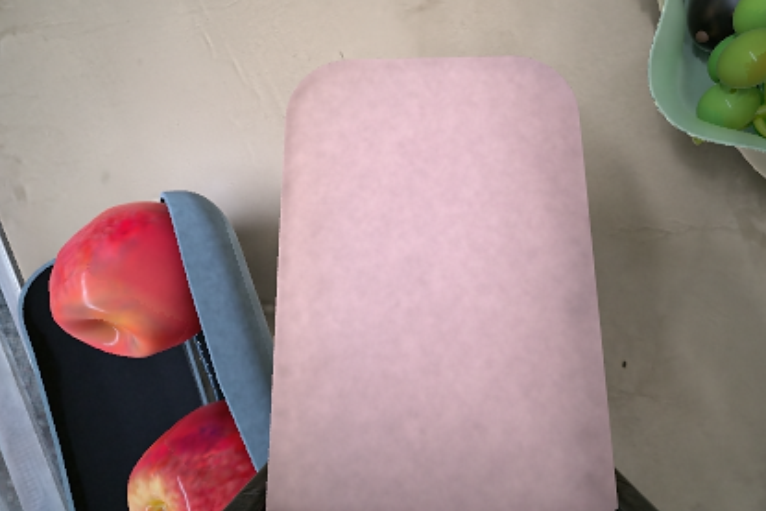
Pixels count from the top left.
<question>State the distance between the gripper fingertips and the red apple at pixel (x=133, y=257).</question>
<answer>Approx. 0.12 m.</answer>
